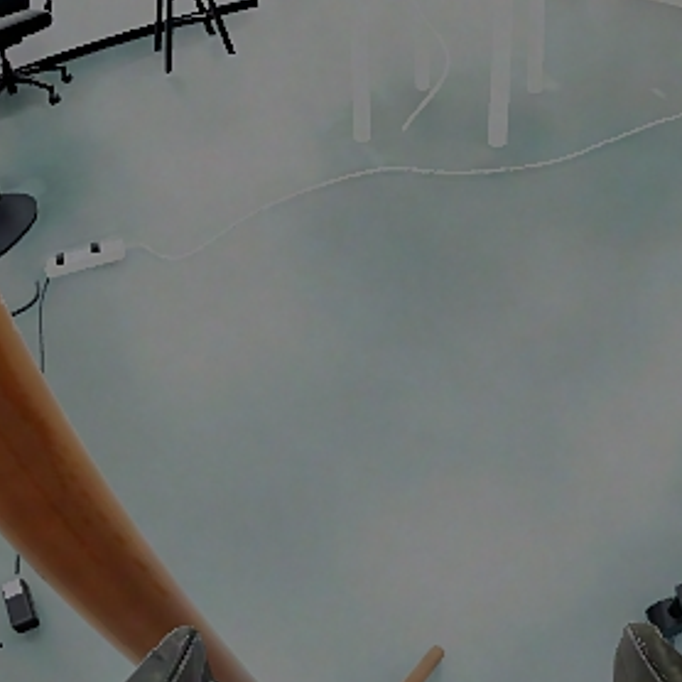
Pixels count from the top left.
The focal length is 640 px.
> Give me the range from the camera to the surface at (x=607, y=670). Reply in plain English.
That's 2.3 feet.
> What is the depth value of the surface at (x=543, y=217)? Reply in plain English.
The camera is 5.0 feet from the surface at (x=543, y=217).
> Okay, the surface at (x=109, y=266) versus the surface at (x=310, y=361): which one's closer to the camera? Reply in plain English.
The surface at (x=310, y=361) is in front.
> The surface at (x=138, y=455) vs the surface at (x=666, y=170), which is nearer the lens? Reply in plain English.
It looks like the surface at (x=138, y=455) is nearer.
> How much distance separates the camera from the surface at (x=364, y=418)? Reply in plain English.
About 3.6 feet.
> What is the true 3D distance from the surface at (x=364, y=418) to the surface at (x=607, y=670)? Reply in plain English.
My estimate is 1.9 feet.
